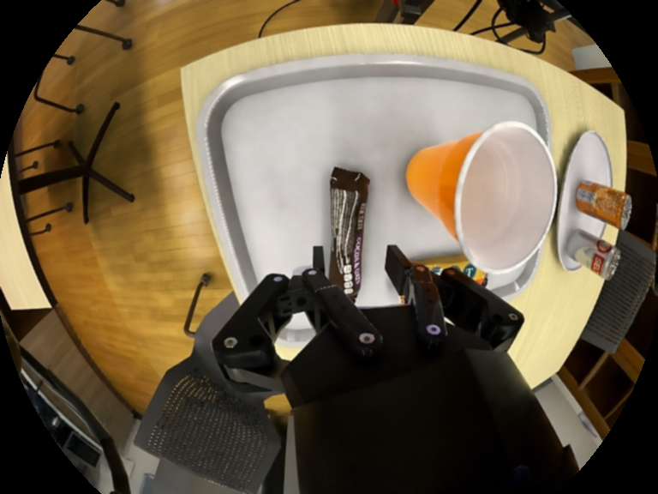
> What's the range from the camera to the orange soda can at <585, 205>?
199 mm.
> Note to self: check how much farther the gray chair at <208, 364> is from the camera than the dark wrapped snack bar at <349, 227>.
457 mm.
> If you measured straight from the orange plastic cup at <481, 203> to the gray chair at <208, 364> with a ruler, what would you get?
863 mm.
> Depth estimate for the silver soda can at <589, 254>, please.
200 mm.
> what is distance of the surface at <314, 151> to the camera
198 mm.
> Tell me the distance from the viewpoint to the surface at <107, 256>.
966 mm.
